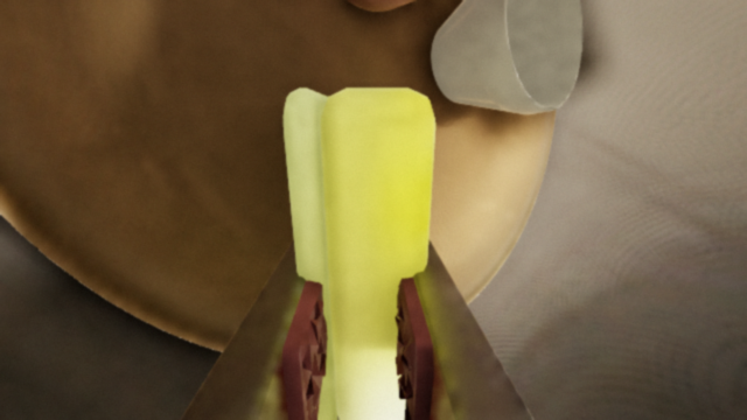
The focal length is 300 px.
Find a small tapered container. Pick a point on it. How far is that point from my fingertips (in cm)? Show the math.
Where the fingertips would meet: pixel (361, 256), depth ~ 7.4 cm
Small tapered container: pixel (479, 61), depth ~ 12.4 cm
Ahead = object depth - fingertip depth = 12.4 - 7.4 = 5.0 cm
Right of the fingertips ~ 4.7 cm
Down from the fingertips ~ -7.3 cm
Straight-line distance = sqrt(ahead**2 + right**2 + down**2) = sqrt(5.0**2 + 4.7**2 + (-7.3)**2) = 10.0 cm
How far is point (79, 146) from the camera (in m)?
0.073
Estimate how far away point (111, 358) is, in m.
0.074
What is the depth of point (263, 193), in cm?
11.4
